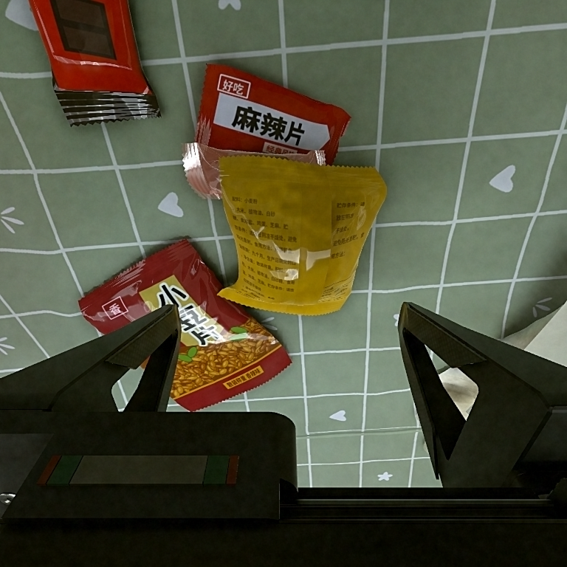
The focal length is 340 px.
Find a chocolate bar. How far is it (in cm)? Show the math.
Position in the image: (77, 59)
Opposite edges: (51, 71), (137, 46)
Size in the image = √((137 - 51)² + (71 - 46)²) = 90 px
Actual size ≈ 4.2 cm
Depth = focal length · actual size / size in the image = 340 · 4.2 / 90 = 15.9 cm
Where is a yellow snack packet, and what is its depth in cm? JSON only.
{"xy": [305, 259], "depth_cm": 17.9}
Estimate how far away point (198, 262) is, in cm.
22.1
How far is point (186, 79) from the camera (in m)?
0.18
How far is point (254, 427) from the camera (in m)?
0.07
